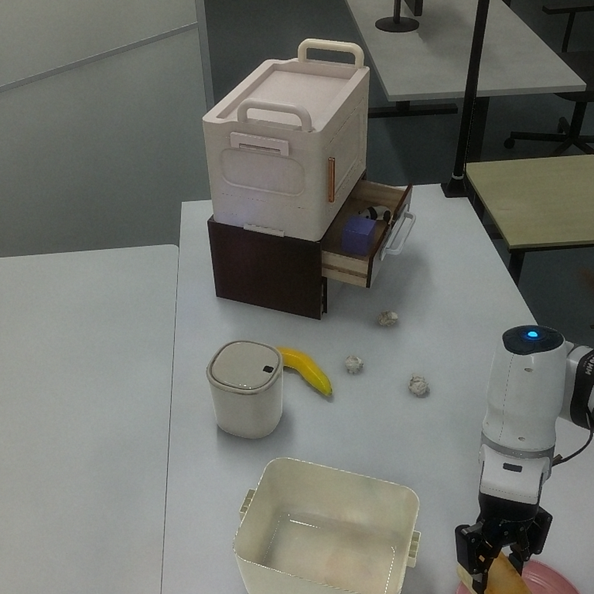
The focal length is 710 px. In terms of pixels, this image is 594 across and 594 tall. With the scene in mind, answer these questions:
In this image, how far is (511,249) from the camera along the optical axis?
1.92 m

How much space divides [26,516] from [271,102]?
0.85 m

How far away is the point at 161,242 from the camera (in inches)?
101.63

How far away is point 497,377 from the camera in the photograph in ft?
2.76

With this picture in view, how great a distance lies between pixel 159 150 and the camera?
2393mm

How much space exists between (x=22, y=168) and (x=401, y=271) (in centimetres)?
114.5

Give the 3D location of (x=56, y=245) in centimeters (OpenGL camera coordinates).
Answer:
(-76.8, 16.4, -225.3)

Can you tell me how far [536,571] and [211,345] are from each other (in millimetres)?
778

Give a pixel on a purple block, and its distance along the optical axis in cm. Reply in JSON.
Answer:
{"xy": [357, 240], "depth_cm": 154.1}

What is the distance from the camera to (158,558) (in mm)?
1147

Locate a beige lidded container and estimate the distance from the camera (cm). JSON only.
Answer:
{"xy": [252, 382], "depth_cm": 125.0}

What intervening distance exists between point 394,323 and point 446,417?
0.28m

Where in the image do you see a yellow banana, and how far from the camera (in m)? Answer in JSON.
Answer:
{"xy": [315, 374], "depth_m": 1.410}

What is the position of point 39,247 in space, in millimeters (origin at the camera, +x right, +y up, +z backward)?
(-806, 154, -2210)

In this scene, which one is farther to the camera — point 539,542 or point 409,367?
point 409,367

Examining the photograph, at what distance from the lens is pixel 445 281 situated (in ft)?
5.55

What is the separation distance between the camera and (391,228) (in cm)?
156.1

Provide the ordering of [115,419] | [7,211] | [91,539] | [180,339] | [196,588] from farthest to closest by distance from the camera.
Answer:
[7,211]
[180,339]
[115,419]
[91,539]
[196,588]

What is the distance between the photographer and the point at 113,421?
137.7cm

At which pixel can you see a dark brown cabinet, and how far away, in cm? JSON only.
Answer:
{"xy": [298, 271], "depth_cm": 152.2}

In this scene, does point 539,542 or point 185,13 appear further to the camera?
point 185,13
